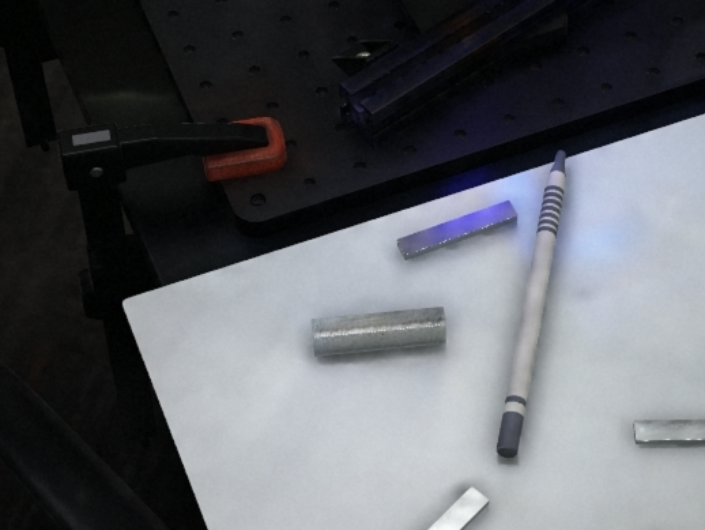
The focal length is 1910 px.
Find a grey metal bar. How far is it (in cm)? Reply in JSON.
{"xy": [489, 215], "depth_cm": 88.0}
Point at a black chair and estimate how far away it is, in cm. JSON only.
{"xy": [86, 492], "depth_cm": 95.7}
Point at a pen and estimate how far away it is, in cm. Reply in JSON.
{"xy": [531, 300], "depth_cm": 84.6}
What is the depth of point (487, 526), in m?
0.793
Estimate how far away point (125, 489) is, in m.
0.958
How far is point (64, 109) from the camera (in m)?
1.930
